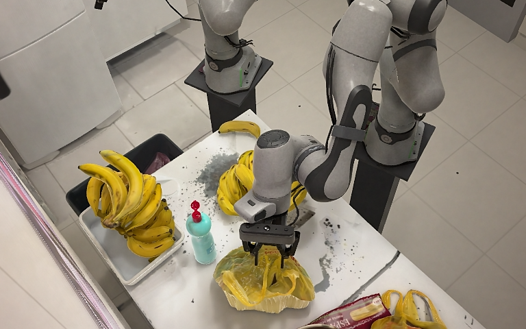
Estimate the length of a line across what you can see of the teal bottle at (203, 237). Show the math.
True span: about 5.8 cm
Edges: (191, 241), (212, 235)
Span in the image = sqrt((212 - 191)^2 + (241 - 235)^2) = 22 px
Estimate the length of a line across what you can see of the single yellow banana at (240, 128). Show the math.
True span: about 12.9 cm
Edges: (221, 125), (260, 131)
Span in the image = sqrt((260 - 221)^2 + (131 - 125)^2) = 39 px
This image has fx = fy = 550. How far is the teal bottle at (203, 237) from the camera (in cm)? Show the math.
Depth = focal length * true span / span in the image = 550 * 5.8 / 22 = 145.0 cm
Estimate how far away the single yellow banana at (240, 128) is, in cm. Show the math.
Depth = focal length * true span / span in the image = 550 * 12.9 / 39 = 181.9 cm
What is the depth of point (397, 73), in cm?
138.1
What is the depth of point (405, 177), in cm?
167.7
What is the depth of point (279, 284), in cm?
135.5
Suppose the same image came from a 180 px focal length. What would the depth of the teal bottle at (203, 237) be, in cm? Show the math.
Depth = focal length * true span / span in the image = 180 * 5.8 / 22 = 47.5 cm
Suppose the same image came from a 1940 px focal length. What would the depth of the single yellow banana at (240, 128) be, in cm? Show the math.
Depth = focal length * true span / span in the image = 1940 * 12.9 / 39 = 641.7 cm
